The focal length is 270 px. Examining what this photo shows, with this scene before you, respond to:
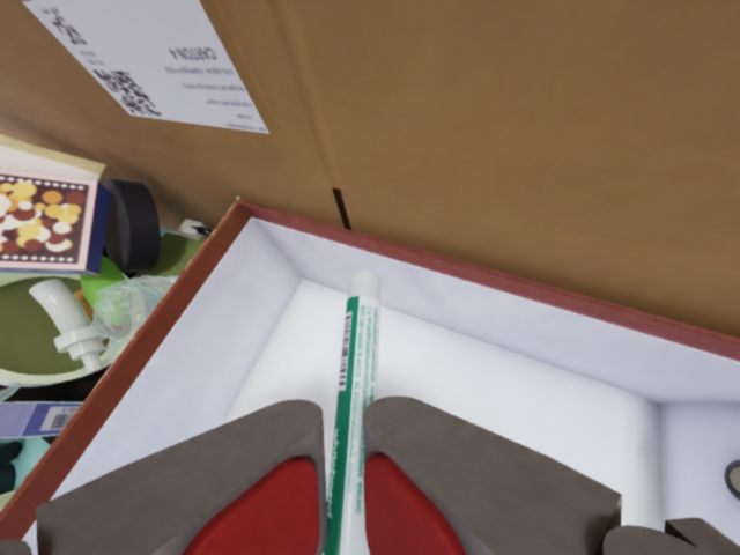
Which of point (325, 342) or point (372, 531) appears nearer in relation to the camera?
point (372, 531)

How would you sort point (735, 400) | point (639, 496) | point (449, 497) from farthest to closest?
point (639, 496), point (735, 400), point (449, 497)

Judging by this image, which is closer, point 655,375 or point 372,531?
point 372,531

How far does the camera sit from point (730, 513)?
0.402ft

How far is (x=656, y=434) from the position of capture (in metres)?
0.17

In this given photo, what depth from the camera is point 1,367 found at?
17.9cm

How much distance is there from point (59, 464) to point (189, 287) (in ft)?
0.27

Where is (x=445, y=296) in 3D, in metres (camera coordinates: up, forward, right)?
(-0.011, 0.155, 0.044)

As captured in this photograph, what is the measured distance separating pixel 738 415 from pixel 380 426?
0.634 feet

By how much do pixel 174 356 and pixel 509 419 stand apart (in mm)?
208

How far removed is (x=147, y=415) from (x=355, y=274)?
0.438 feet

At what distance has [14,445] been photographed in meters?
0.20

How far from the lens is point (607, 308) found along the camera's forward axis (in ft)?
0.35

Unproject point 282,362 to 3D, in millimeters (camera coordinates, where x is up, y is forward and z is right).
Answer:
(-67, 211, -69)

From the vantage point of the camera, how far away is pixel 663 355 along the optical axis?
120 mm

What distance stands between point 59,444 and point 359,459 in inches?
4.87

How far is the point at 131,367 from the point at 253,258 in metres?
0.08

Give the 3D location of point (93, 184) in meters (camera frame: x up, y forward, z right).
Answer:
(0.060, 0.171, -0.178)

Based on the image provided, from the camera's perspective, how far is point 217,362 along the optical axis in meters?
0.17

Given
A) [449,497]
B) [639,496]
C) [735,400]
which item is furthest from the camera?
[639,496]

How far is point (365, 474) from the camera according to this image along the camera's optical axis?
0.06 m

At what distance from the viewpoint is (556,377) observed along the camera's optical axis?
18.6 centimetres
